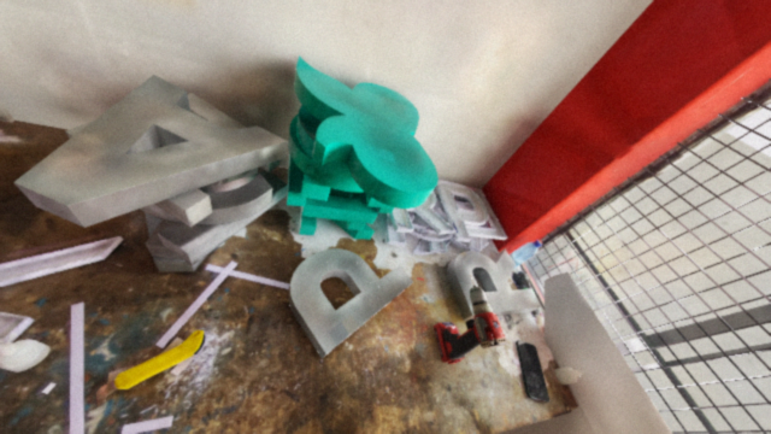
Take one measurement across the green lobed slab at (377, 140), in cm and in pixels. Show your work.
Physical size ≈ 43.6 cm
Opposite edges: (294, 88), (438, 178)
Apparent size = √((438 - 294)² + (178 - 88)²) = 170 px
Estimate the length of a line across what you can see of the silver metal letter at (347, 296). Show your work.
Physical size ≈ 23.9 cm
Opposite edges: (313, 254), (367, 320)
Apparent size = √((367 - 313)² + (320 - 254)²) = 85 px
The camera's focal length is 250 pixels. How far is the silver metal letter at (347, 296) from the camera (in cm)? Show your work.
Distance = focal length · physical size / apparent size = 250 · 23.9 / 85 = 70.3 cm
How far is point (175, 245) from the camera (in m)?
0.499
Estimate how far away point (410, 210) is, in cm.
93.2
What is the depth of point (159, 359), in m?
0.487
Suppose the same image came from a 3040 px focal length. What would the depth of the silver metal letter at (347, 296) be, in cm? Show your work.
Distance = focal length · physical size / apparent size = 3040 · 23.9 / 85 = 854.8 cm
